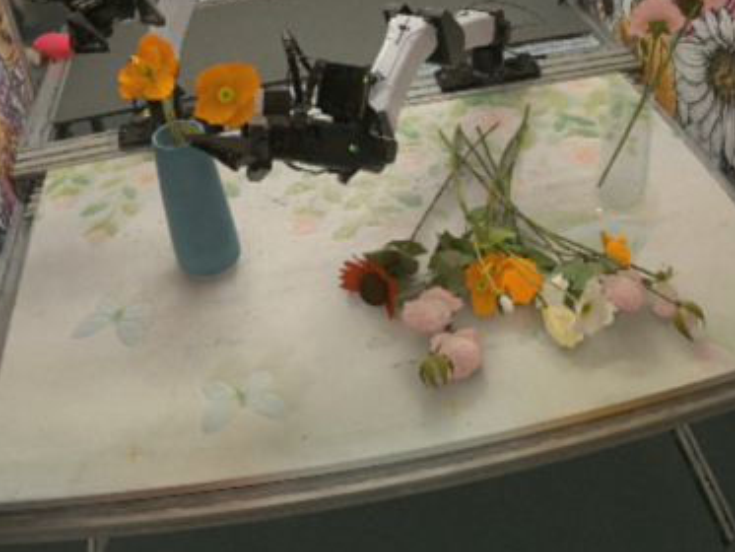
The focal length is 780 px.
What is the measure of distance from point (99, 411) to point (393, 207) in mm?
524

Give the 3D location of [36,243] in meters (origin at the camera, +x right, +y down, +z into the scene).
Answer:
(-0.529, -0.045, 1.167)

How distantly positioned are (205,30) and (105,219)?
0.696 m

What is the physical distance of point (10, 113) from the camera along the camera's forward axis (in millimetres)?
1372

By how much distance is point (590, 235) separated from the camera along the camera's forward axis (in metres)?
1.091

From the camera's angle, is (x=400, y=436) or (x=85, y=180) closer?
(x=400, y=436)

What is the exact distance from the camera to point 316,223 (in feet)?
3.795

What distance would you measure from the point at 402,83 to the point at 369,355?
36.1 cm

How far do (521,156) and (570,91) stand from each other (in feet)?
0.763

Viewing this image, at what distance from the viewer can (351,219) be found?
1158 mm

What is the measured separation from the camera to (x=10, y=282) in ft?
3.884

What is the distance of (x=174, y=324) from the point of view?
1.022 meters

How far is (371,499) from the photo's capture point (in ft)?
2.850

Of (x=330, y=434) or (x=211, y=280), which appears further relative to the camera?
(x=211, y=280)

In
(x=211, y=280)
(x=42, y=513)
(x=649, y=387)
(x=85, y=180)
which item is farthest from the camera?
(x=85, y=180)

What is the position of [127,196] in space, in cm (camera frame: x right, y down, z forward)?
(-39.9, -13.0, 124.3)

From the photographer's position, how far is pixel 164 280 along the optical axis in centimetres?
108.6
